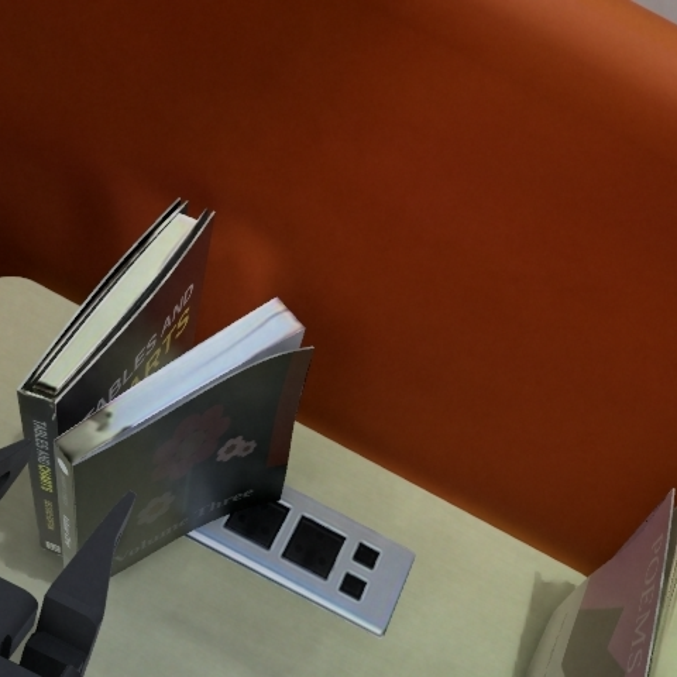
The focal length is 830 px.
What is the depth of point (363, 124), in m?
0.424
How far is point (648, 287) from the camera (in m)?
0.427
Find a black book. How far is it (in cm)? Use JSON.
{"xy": [246, 404], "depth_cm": 46.9}
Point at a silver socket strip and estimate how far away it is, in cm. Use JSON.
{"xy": [265, 538], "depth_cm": 59.0}
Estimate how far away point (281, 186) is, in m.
0.480
